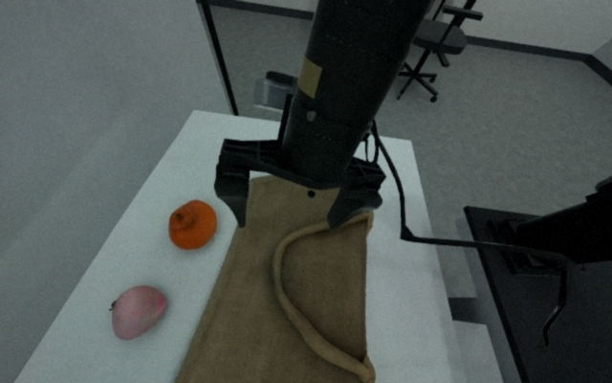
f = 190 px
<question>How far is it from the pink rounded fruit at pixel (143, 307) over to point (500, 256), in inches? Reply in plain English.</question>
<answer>Close to 22.2 in.</answer>
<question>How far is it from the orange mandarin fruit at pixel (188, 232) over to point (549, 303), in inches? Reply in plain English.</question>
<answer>Close to 22.7 in.</answer>
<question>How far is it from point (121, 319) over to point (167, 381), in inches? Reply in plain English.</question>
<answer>Close to 4.3 in.</answer>
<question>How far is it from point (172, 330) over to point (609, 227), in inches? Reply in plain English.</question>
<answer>Close to 23.4 in.</answer>
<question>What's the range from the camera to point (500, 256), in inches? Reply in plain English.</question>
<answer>Estimated at 12.4 in.</answer>
